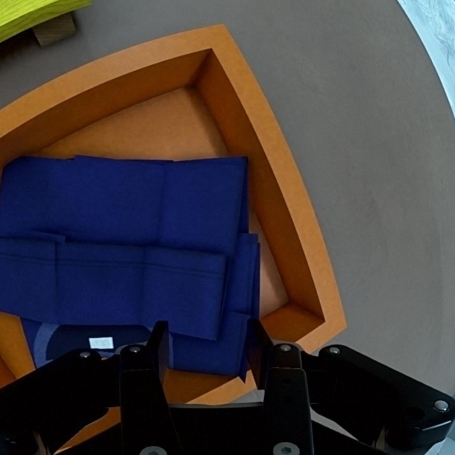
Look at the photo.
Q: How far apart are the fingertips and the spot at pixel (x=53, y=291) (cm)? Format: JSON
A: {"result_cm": 13.8}
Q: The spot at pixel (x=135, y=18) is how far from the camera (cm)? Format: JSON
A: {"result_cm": 21.9}
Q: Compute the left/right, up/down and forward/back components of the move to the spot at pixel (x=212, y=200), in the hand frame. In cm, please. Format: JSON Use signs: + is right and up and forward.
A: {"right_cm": 0.6, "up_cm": 7.9, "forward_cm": 8.7}
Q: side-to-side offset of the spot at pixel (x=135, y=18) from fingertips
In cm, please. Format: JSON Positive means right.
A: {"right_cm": -7.5}
